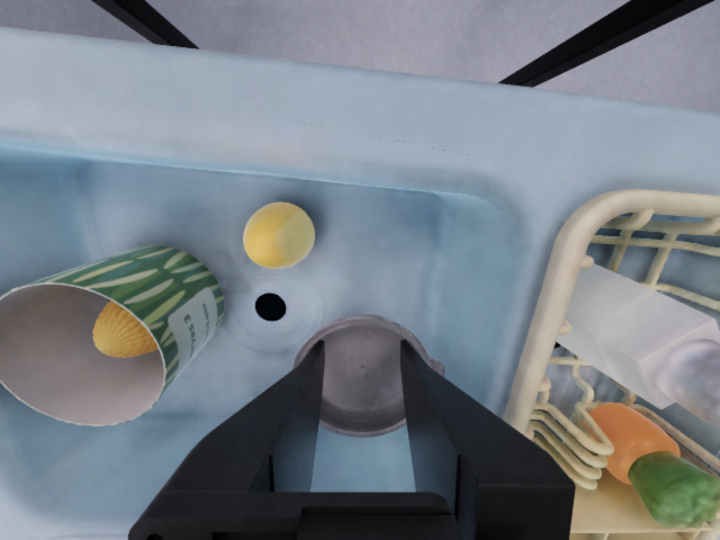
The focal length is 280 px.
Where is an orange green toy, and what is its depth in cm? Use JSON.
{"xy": [694, 491], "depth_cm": 12.1}
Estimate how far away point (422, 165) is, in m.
0.09
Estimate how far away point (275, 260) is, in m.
0.11
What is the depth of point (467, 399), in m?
0.09
